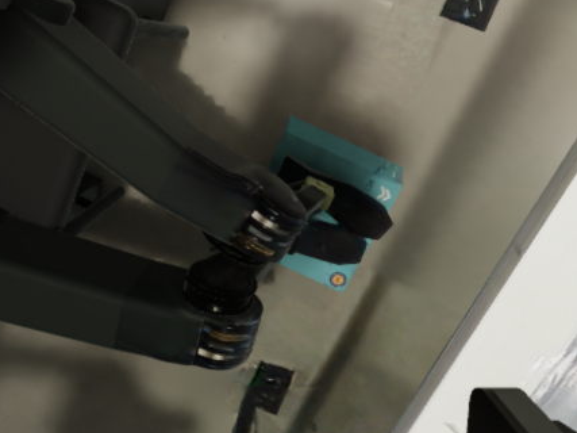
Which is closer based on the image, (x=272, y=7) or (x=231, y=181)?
(x=231, y=181)

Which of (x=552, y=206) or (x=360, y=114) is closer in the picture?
(x=552, y=206)

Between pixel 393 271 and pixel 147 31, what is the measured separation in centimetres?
72.8

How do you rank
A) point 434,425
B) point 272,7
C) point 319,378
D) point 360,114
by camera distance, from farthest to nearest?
point 319,378, point 360,114, point 272,7, point 434,425

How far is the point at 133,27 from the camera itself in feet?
2.002

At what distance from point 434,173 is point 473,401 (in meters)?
1.017

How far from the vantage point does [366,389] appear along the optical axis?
48.98 inches

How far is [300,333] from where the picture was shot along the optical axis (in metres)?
1.202

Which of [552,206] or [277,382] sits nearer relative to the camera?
[552,206]

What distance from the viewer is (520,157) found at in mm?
1047

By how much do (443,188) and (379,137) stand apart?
176 millimetres

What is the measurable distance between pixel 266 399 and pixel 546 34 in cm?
101.3

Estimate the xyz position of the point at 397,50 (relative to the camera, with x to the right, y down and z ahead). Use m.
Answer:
(0.214, -0.327, 0.984)

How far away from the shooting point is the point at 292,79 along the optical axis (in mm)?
1008

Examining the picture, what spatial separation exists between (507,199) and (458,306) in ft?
0.860

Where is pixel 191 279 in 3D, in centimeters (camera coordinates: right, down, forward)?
(-12.2, 7.8, 61.7)

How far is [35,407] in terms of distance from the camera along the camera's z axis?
1.311 metres

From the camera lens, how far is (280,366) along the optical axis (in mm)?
1234

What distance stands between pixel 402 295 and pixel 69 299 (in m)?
0.775

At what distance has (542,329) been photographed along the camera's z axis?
0.414m

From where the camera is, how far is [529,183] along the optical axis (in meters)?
1.064

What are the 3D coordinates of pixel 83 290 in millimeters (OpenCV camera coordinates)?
(-248, 88, 586)

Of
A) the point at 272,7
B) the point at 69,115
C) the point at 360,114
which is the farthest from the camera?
the point at 360,114
